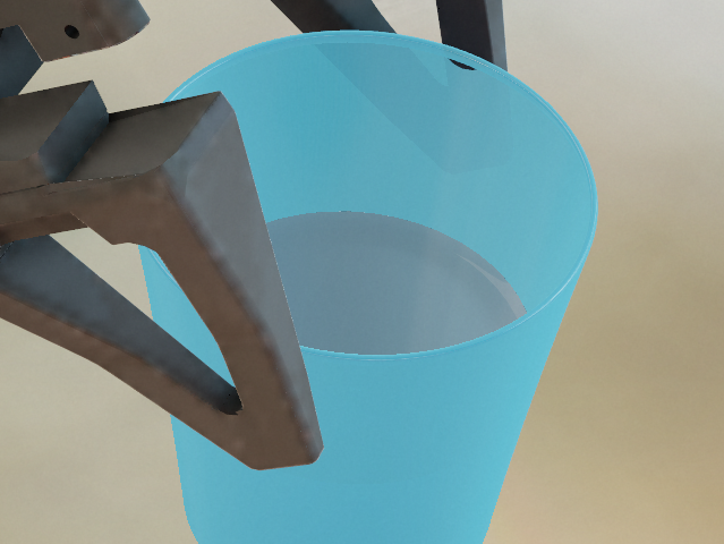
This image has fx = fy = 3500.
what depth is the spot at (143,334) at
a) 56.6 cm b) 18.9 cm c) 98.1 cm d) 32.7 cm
a
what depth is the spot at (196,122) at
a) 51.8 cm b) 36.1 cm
a
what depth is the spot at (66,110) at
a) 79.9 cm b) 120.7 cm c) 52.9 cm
c
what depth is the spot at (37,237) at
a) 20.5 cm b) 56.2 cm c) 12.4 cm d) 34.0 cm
b
